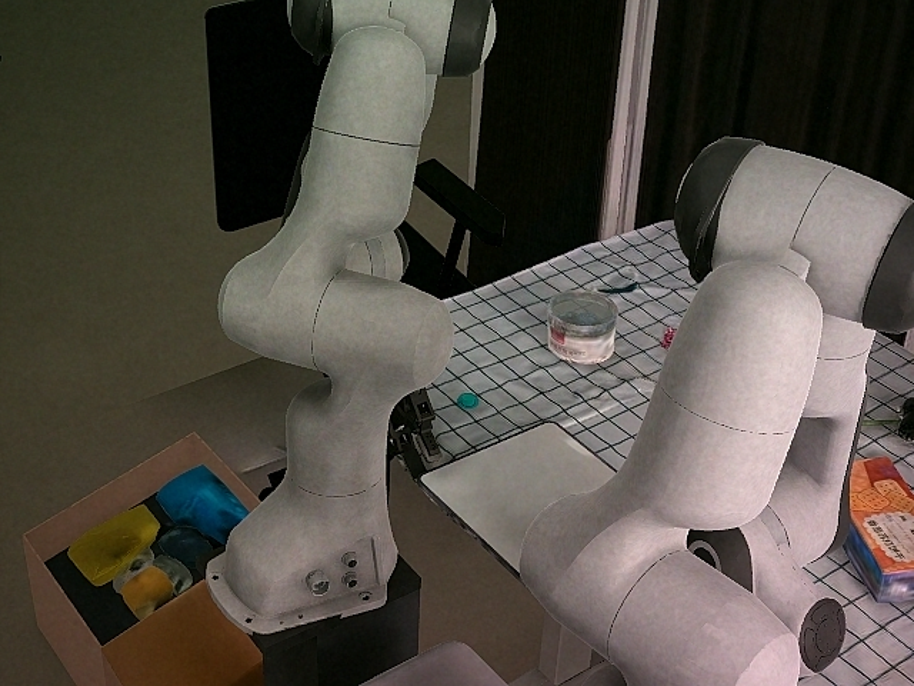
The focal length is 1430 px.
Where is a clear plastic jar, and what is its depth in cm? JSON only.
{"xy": [569, 345], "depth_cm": 202.5}
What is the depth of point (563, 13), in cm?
271.2
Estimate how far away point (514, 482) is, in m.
1.808
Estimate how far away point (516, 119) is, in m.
3.006
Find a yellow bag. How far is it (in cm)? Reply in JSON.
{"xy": [100, 569], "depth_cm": 245.0}
